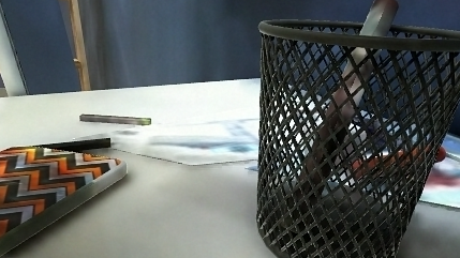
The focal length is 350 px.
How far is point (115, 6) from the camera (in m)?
1.288
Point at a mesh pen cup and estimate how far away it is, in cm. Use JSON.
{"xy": [344, 236], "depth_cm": 16.7}
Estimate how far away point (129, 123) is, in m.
0.311
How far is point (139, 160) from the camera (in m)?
0.246
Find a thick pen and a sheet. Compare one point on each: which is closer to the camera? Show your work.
Thick pen: at (383, 6), depth: about 17.9 cm
Sheet: at (178, 143), depth: about 27.1 cm
Depths: 17.9 < 27.1
Closer to the camera: thick pen
